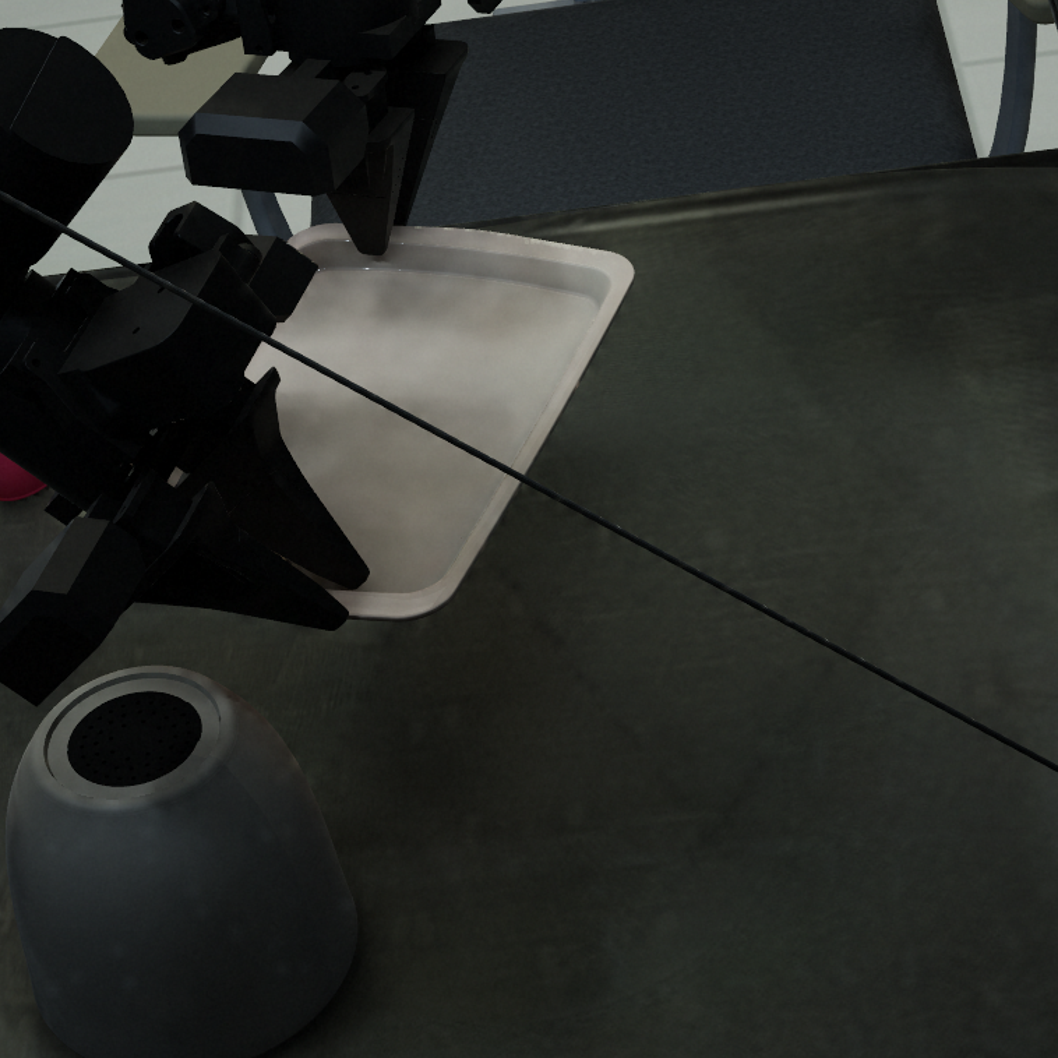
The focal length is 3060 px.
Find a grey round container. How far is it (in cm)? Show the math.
Location: (173, 856)
Edge pixels: (16, 921), (323, 819)
Size in pixels = √((323 − 16)² + (921 − 819)²) = 324 px
True size ≈ 11.6 cm
Distance from the camera = focal length × true size / size in pixels = 3060 × 11.6 / 324 = 109.6 cm
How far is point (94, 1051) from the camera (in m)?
1.109
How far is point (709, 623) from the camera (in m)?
1.243
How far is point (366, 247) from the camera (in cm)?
122.2
